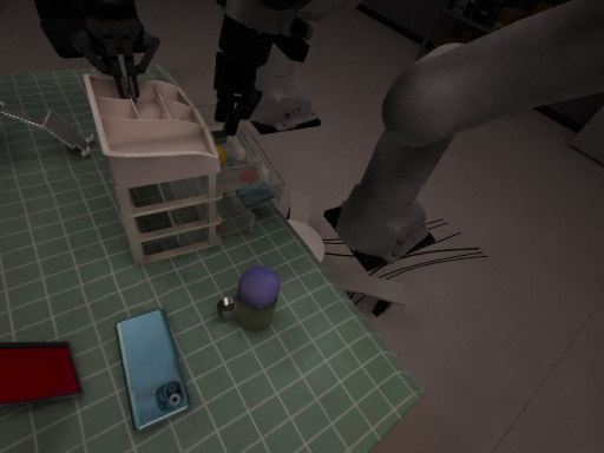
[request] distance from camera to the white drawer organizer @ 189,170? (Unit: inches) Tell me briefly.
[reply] Around 19.9 inches.
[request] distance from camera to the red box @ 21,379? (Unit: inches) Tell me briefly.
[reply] Around 16.2 inches.
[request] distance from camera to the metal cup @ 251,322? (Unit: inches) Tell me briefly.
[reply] Around 21.4 inches.
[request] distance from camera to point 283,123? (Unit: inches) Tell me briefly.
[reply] Around 38.7 inches.
